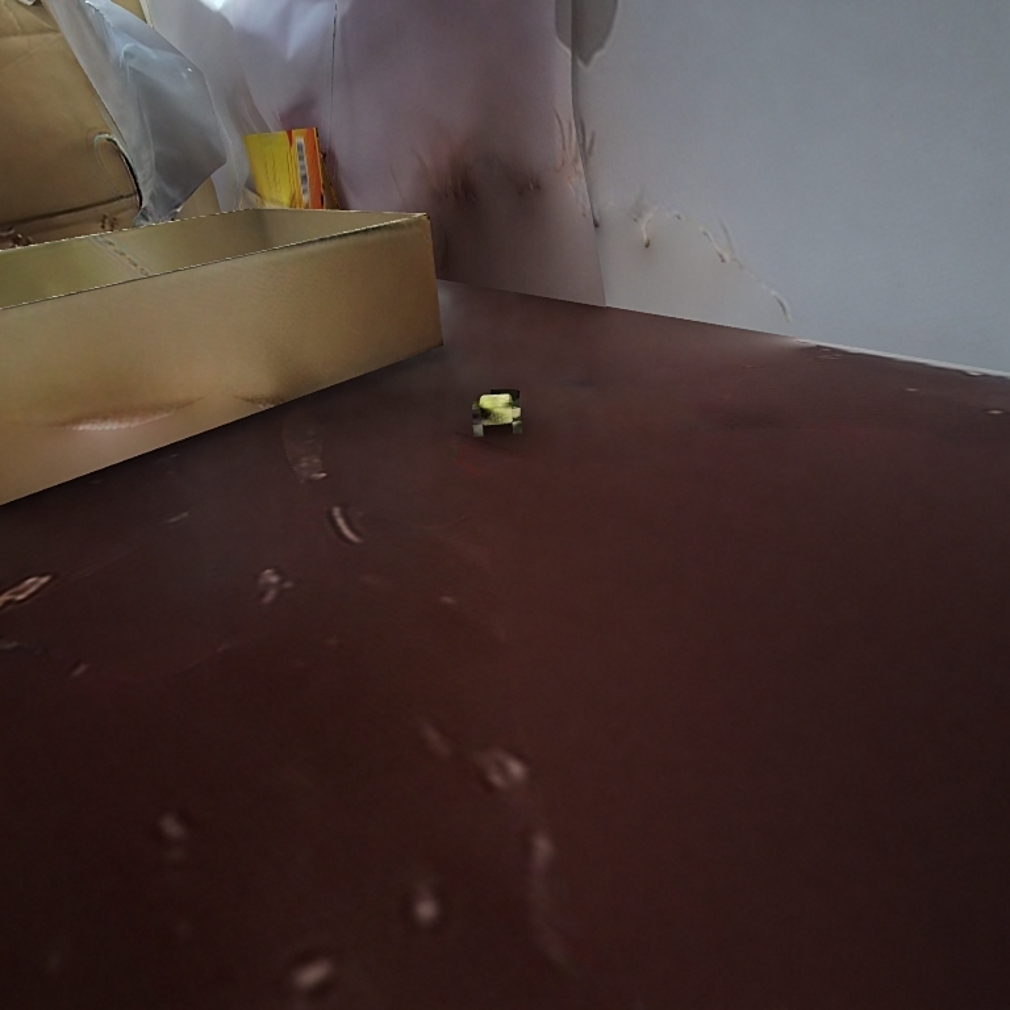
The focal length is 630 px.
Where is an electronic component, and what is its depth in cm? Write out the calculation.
Pixel: (491, 405)
Opposite edges: (472, 413), (520, 409)
Size in the image = sqrt((520 - 472)^2 + (413 - 409)^2) = 48 px
Real size: about 1.5 cm
Depth = focal length * real size / size in the image = 630 * 1.5 / 48 = 19.7 cm
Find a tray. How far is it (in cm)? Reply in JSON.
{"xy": [74, 363], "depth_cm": 18.5}
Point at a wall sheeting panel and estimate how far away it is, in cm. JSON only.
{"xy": [521, 65], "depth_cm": 30.3}
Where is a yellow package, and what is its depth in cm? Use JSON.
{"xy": [292, 179], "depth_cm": 47.4}
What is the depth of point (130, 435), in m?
0.203
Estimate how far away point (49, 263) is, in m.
0.299
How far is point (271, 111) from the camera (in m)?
0.457
